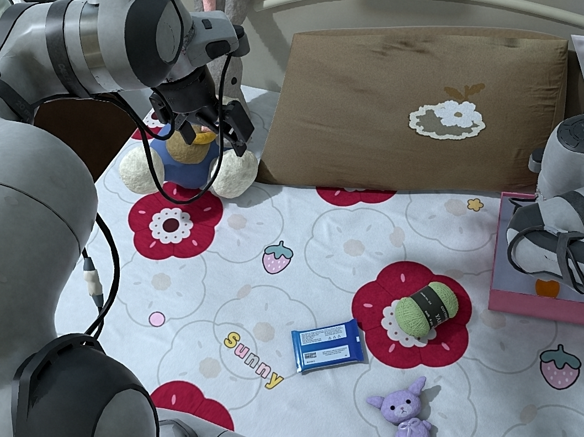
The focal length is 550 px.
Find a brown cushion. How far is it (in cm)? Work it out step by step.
Position in the image: (373, 105)
Opposite edges: (421, 190), (424, 25)
Apparent size = √((424 − 421)² + (190 − 25)²) = 165 px
Actual size ≈ 33.9 cm
Distance = focal length × actual size ÷ apparent size = 550 × 33.9 ÷ 165 = 113.0 cm
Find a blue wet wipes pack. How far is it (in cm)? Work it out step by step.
Position in the image: (330, 347)
Opposite edges: (294, 351), (359, 339)
Apparent size = √((359 − 294)² + (351 − 339)²) = 66 px
Actual size ≈ 12.8 cm
Distance = focal length × actual size ÷ apparent size = 550 × 12.8 ÷ 66 = 106.7 cm
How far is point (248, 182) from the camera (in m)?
1.22
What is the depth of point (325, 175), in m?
1.20
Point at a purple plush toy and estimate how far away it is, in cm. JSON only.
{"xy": [391, 406], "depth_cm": 94.4}
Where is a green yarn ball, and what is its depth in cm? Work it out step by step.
Position in the image: (431, 297)
Opposite edges: (398, 325), (454, 294)
Apparent size = √((454 − 398)² + (325 − 294)²) = 64 px
Actual size ≈ 11.8 cm
Distance = focal length × actual size ÷ apparent size = 550 × 11.8 ÷ 64 = 101.4 cm
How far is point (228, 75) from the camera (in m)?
1.17
